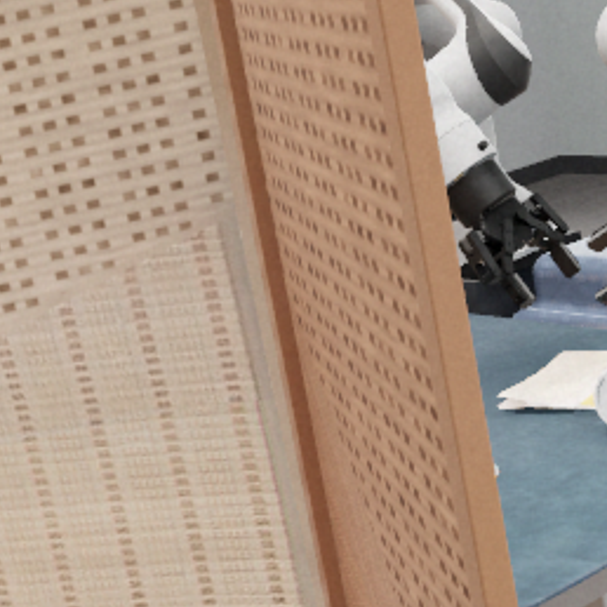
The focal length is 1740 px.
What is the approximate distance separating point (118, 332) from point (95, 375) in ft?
0.154

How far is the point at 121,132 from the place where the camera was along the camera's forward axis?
139.1cm

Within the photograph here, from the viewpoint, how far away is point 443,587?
3.371 feet

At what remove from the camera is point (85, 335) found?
1462 mm

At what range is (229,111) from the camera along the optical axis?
4.407 feet

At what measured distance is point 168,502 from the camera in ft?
4.899

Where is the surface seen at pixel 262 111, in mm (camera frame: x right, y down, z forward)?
(-29, -137, 1250)

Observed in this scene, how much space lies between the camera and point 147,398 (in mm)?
1465

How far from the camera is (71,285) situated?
1450mm

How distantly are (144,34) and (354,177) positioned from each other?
0.405 meters

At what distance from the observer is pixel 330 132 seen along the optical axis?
1.044m

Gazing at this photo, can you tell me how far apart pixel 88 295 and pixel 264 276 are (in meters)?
0.193

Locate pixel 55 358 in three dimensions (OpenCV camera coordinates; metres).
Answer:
(-0.209, 0.047, 1.479)

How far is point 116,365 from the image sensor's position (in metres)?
1.463

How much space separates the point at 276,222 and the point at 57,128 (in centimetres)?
22.4

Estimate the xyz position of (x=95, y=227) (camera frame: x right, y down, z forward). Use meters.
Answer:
(-0.169, -0.062, 1.426)

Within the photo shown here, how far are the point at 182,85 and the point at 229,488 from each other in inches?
13.53
